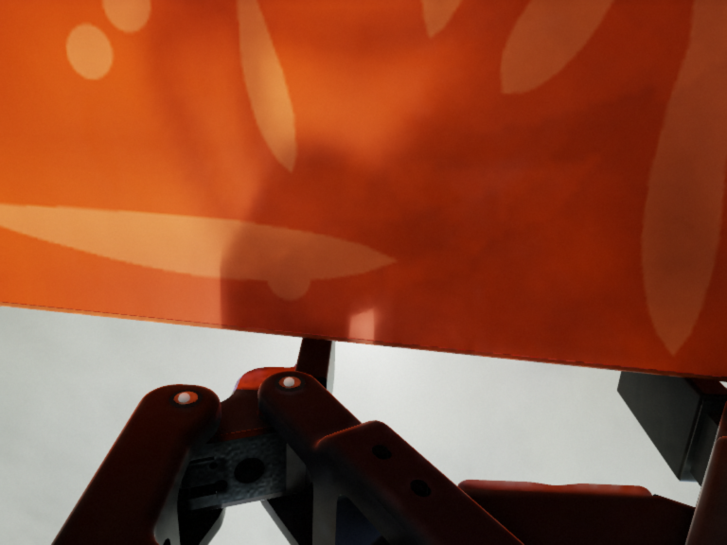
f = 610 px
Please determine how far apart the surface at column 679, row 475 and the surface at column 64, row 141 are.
14.9 centimetres
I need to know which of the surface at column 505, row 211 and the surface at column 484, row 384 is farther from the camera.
the surface at column 484, row 384
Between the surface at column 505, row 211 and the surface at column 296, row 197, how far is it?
4.2 centimetres
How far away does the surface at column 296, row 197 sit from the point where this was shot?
12.6 centimetres
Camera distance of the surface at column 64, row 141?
12.9 centimetres
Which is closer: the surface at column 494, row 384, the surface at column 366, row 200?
the surface at column 366, row 200
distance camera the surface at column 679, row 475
13.2 centimetres
